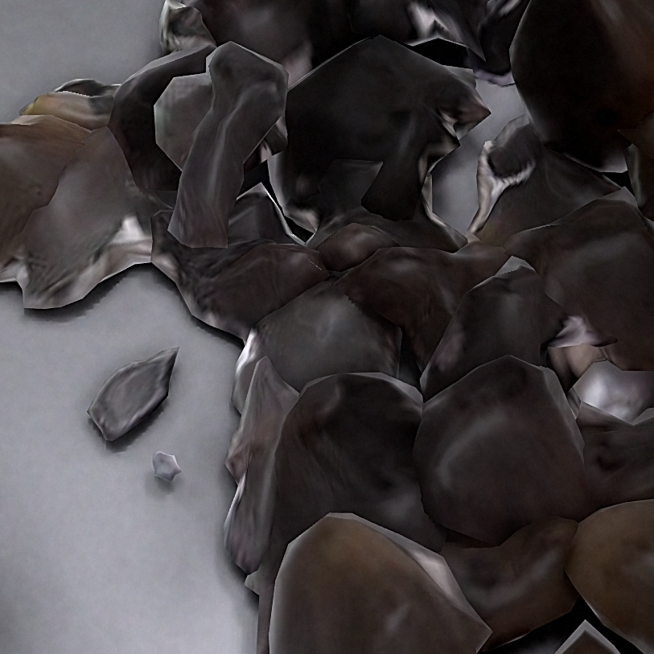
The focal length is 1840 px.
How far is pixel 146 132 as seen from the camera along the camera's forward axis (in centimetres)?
32.7

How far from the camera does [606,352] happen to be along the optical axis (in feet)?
0.999

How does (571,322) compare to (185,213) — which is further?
(571,322)

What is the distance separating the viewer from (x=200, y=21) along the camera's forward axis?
0.350m

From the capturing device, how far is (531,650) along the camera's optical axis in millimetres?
289

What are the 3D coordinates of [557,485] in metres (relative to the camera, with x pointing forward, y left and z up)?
(0.281, -0.035, -0.024)

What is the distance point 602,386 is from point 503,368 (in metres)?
0.028

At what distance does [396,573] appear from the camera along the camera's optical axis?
0.249m

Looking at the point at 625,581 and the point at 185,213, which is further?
the point at 625,581

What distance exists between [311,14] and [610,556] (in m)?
0.129

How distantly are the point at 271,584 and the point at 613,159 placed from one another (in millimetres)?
98

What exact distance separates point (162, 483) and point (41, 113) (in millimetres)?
75

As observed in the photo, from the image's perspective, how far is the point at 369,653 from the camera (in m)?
0.244

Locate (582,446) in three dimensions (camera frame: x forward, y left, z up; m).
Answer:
(0.292, -0.040, -0.019)

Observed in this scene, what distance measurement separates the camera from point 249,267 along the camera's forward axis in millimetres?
314

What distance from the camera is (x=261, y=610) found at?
0.284 metres

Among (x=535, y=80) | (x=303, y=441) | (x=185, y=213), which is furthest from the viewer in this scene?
(x=535, y=80)
